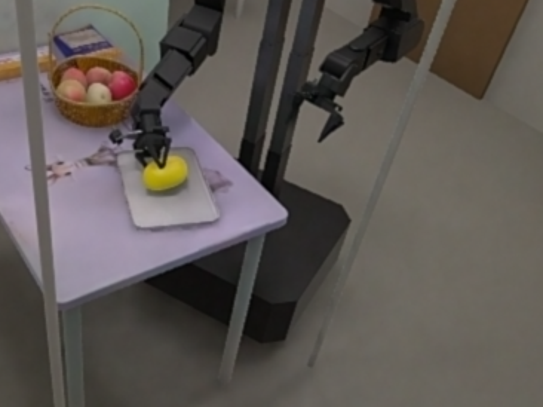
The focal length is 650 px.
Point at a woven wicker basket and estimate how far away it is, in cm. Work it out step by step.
Position in the image: (97, 112)
Endpoints: (95, 4), (95, 127)
Apparent size = 127 - 4 = 123 px
Actual size ≈ 31.2 cm
Distance = focal length · actual size / apparent size = 650 · 31.2 / 123 = 164.9 cm
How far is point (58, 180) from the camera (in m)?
1.622
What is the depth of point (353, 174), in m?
3.022
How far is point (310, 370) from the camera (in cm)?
221.5
